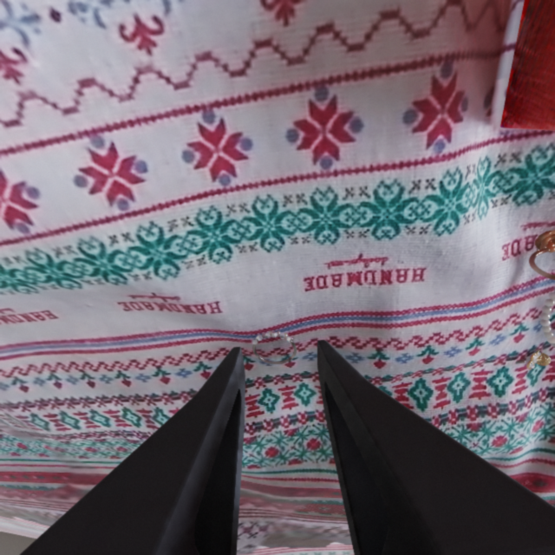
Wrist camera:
**What is the Euclidean distance between the small silver ring at (290,338) and point (363,534) (m)? Roughly is fine.**
0.06

**Determine the additional camera distance of the small silver ring at (290,338) over point (363,534). [m] Roughly is fine.**
0.04

**Looking at this photo, is point (425,485) farther from the camera than point (218,426)?**
no

**Where along the depth axis is point (326,387), counting from the camera (m)? Roughly is fine.**
0.10

**Range to point (514,81) (m)? Roughly is fine.**
0.08

**Need depth of point (231,546) from the camera. [m] Roughly is fine.**
0.07

**What's the camera depth reading for point (360,513) (m)? Roughly is fine.**
0.08

